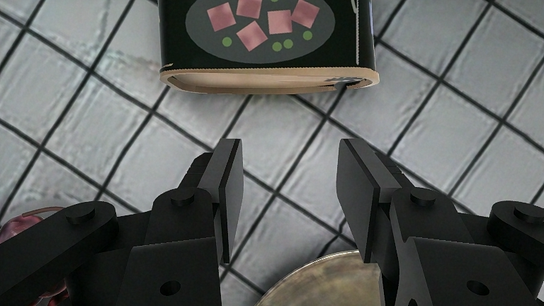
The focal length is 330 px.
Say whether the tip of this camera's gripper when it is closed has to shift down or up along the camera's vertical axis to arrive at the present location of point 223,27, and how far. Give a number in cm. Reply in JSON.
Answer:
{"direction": "up", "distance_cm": 5.2}

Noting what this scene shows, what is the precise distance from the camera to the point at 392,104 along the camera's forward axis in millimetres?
169

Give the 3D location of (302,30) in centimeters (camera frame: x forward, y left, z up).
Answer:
(12.2, -1.1, 4.5)

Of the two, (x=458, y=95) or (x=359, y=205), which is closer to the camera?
(x=359, y=205)

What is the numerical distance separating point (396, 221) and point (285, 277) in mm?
110

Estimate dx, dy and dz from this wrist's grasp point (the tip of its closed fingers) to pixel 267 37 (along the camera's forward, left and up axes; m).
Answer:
(0.012, 0.008, 0.049)

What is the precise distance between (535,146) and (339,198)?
5.04 inches

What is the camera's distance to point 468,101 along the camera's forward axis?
0.551ft

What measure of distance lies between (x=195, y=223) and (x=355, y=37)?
0.095 meters

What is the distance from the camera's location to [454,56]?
16.9cm

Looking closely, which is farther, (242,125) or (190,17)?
(242,125)

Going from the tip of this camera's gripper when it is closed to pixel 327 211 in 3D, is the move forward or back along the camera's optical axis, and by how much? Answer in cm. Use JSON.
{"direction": "forward", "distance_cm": 6.3}

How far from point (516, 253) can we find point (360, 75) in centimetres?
7.9

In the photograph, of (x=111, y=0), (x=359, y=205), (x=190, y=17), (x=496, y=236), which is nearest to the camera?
(x=496, y=236)

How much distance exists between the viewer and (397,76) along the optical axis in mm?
169

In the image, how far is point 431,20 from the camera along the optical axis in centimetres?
16.8

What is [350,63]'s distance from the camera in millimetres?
123

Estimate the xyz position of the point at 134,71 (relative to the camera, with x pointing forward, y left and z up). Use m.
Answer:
(0.169, 0.070, 0.041)

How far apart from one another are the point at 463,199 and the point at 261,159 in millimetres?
107

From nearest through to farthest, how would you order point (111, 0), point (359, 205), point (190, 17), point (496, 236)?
point (496, 236) → point (359, 205) → point (190, 17) → point (111, 0)

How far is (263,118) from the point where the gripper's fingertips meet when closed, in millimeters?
66

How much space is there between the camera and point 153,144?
16.9 centimetres

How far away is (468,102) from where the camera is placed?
168 mm

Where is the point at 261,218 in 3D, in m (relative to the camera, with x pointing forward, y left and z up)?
(0.173, 0.005, -0.034)

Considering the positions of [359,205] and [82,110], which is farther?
[82,110]

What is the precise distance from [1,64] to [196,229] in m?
0.174

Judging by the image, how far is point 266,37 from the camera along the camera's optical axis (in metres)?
0.121
